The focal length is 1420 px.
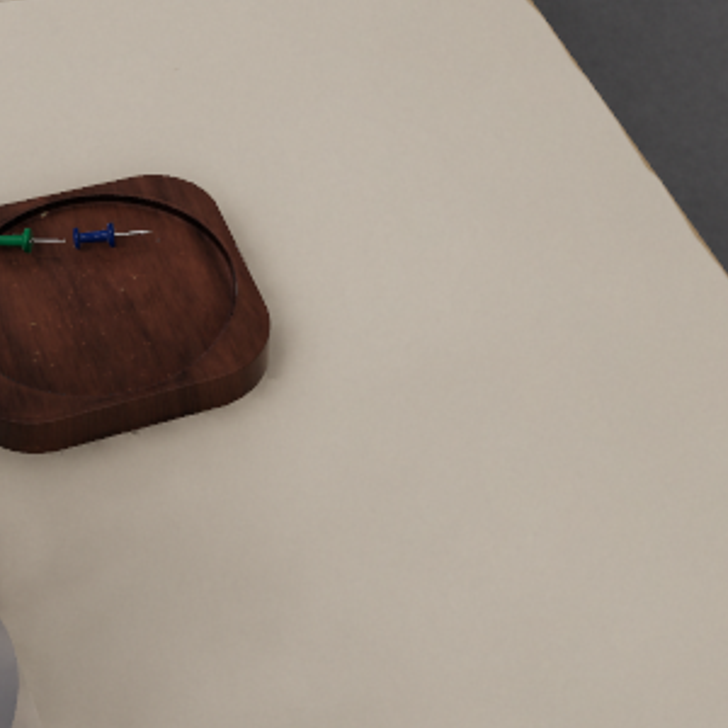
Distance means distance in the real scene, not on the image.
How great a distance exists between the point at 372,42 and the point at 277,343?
0.159 meters

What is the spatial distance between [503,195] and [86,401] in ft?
0.552

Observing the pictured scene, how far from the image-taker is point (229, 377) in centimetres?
40.6

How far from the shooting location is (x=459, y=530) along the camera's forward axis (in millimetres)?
393

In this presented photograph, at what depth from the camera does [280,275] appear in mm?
452

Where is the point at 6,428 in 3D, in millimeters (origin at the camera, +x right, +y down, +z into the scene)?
(-99, 18, 391)

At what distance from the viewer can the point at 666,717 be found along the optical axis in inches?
14.24

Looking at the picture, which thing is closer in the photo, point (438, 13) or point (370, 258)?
point (370, 258)

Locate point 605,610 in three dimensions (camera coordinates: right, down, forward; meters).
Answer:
(0.063, 0.064, 0.380)

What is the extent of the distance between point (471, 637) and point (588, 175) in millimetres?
189

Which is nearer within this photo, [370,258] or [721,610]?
[721,610]

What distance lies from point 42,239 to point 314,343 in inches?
3.60

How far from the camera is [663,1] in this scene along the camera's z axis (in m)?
0.947

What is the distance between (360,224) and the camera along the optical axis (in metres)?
0.470

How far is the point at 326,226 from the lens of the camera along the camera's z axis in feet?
1.535

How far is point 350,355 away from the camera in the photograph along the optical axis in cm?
43.2

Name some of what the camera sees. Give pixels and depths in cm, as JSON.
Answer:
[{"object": "brown tray", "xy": [141, 338], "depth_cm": 41.5}]
